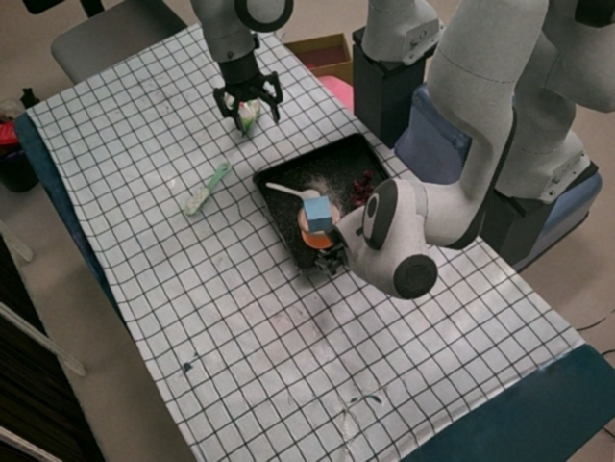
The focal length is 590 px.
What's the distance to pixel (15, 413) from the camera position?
110.6 cm.

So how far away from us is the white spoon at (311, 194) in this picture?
132.2 cm.

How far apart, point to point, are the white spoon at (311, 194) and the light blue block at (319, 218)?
16.7 cm.

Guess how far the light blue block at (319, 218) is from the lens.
116.6 cm.

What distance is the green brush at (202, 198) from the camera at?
133.9 cm.

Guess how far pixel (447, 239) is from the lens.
90.4 cm.

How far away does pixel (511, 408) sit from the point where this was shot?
107.4 cm.

